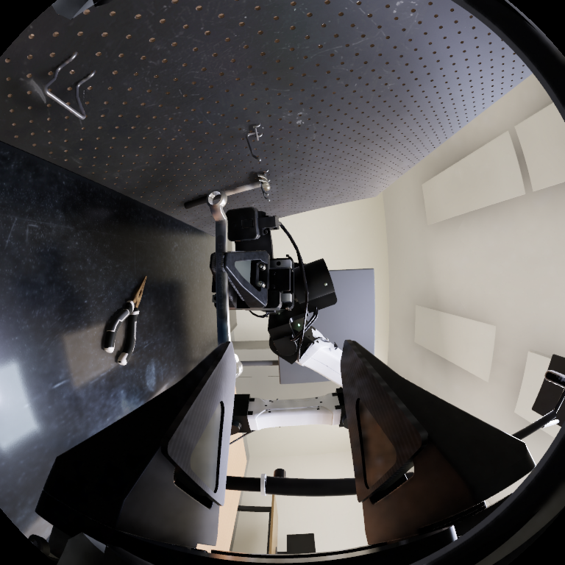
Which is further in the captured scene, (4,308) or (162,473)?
(4,308)

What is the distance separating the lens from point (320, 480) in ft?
0.997

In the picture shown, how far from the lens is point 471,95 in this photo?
0.210 m

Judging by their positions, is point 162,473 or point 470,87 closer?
point 162,473

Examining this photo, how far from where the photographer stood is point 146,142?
22.1 centimetres

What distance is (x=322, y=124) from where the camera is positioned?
29.1 cm

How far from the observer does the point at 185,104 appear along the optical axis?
7.27 inches

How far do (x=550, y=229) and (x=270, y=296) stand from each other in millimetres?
1918

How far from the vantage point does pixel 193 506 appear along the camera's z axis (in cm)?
4.4

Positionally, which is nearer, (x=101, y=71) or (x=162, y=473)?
(x=162, y=473)

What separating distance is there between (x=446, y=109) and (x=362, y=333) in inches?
34.90

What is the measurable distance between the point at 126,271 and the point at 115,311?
6.8cm

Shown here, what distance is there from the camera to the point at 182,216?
1.738 ft

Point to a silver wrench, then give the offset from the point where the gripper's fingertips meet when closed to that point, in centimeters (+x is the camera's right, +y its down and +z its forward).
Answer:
(222, 231), offset (-5.9, -7.8, 12.9)

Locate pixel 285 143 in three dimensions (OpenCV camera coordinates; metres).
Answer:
(0.004, -0.204, 0.328)

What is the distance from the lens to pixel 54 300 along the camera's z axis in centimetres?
18.7

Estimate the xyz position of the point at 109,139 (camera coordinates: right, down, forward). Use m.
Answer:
(-0.180, -0.149, 0.186)

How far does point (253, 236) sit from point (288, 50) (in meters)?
0.216
